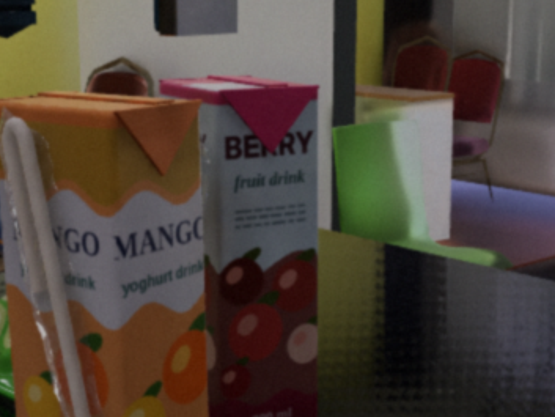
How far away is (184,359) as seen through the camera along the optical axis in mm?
314

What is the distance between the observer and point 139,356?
11.80 inches

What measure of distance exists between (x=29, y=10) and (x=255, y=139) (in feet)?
0.263

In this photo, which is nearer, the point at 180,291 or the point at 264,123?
the point at 180,291

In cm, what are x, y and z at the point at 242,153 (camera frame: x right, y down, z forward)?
(-1.1, -1.7, 34.9)

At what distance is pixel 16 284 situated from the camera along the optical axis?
12.59 inches

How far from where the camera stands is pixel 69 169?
0.296 metres

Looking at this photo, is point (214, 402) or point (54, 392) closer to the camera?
point (54, 392)

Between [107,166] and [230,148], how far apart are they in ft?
0.223

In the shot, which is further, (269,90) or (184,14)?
(269,90)

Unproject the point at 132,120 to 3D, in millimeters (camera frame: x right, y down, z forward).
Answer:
(-38, -23, 287)

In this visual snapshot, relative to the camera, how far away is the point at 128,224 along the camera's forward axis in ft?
0.955

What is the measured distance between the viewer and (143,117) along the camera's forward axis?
11.40 inches

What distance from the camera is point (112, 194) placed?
287 mm

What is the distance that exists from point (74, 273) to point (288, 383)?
10.1cm

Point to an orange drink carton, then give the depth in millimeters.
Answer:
(65, 173), 297 millimeters

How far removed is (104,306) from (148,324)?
1.4 centimetres

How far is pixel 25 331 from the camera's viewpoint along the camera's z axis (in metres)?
0.321
